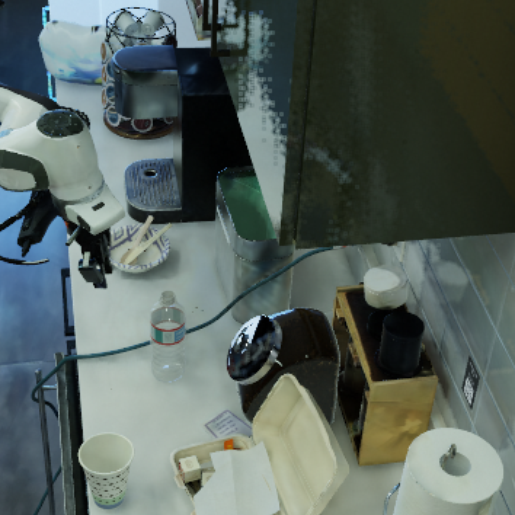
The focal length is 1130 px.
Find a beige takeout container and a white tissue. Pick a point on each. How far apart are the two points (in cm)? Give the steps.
Beige takeout container: at (312, 444), depth ≈ 190.4 cm
White tissue: at (236, 499), depth ≈ 187.1 cm
Gap across the image ≈ 15.3 cm
Depth gap = 190.4 - 187.1 = 3.3 cm
Distance = sqrt(gap across the image^2 + depth gap^2) = sqrt(15.3^2 + 3.3^2) = 15.7 cm
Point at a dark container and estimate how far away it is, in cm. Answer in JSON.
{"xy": [319, 373], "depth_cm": 195.5}
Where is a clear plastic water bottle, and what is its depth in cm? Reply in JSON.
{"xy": [166, 309], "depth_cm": 202.5}
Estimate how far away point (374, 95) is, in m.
1.377
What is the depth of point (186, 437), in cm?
201.7
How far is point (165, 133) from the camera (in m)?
2.775
